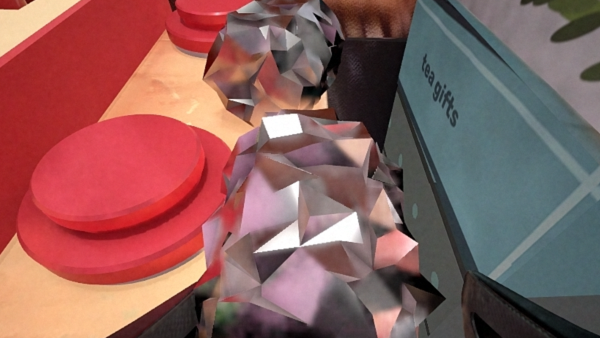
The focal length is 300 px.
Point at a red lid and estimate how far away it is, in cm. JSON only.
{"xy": [108, 211], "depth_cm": 11.6}
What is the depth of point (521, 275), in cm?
20.2
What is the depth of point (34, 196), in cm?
11.9
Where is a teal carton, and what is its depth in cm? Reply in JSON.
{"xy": [511, 163], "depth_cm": 19.9}
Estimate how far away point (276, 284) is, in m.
0.072
